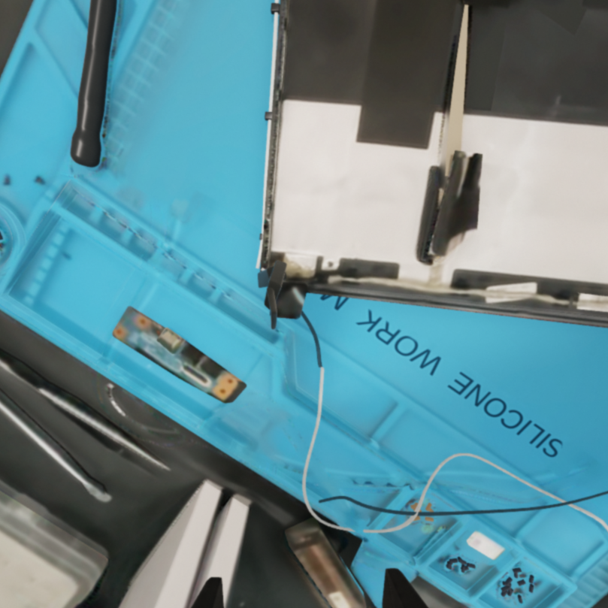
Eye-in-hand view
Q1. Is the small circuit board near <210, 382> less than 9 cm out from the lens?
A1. no

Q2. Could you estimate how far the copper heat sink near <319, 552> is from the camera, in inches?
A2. The camera is 8.0 in from the copper heat sink near <319, 552>.

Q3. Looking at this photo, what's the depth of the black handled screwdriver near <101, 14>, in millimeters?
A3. 149 mm or so.

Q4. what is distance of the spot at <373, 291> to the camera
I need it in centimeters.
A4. Looks like 17.9 cm.

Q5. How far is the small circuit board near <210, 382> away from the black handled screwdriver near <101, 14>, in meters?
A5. It's about 0.185 m.

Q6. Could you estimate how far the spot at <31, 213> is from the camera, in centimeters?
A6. Somewhere near 17.4 cm.

